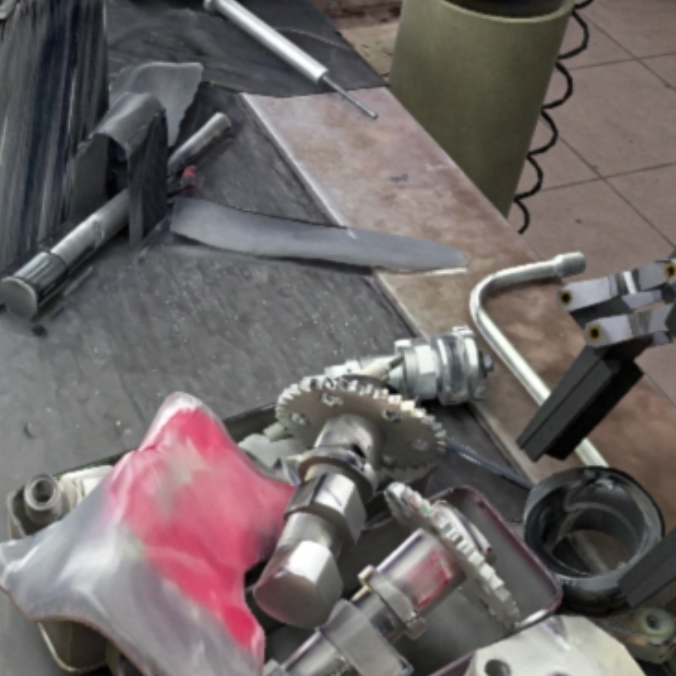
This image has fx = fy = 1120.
How much is the distance from point (119,575) to the grey strip at (362,242) in inches? Number only. Answer: 12.0
What is the direct line distance between point (468,163) and the camshaft at (451,553) in inches? Number only. Answer: 29.6
Between the silver pin punch at (253,26) and the grey strip at (362,242), what's closest to the camera? Answer: grey strip
Tell me the distance between the silver pin punch at (253,26) and point (211,30). Report lengths in inches. Number only. Answer: 1.3
How far away does the camshaft at (451,553) sit from the point where this was shot in inches? Number only. Answer: 16.0
is point (89,379) further away than 42 in from cam
Yes or no? Answer: No
